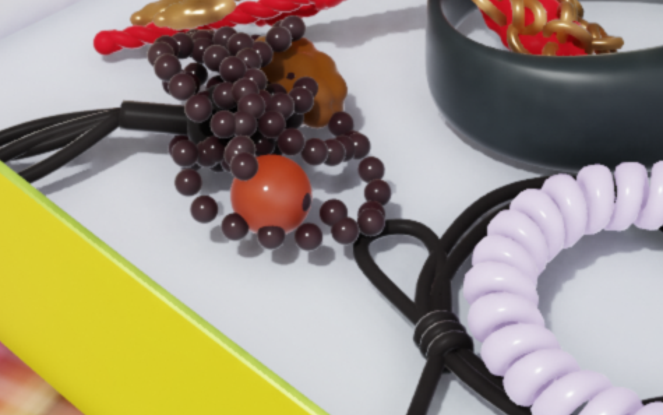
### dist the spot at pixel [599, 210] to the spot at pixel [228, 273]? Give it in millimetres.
~51 millimetres

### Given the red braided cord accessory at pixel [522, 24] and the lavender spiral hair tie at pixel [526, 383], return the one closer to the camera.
The nearer one is the lavender spiral hair tie.

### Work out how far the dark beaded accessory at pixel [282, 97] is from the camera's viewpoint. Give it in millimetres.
I'd estimate 262 millimetres.

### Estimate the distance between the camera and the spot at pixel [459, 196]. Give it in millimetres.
It's roughly 272 millimetres from the lens.

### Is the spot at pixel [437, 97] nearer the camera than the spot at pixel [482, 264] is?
No.

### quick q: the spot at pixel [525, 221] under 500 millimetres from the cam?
Yes.

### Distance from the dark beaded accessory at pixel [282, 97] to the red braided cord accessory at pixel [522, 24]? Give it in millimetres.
Close to 38 millimetres.

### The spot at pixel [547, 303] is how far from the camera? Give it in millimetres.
255 millimetres or so.

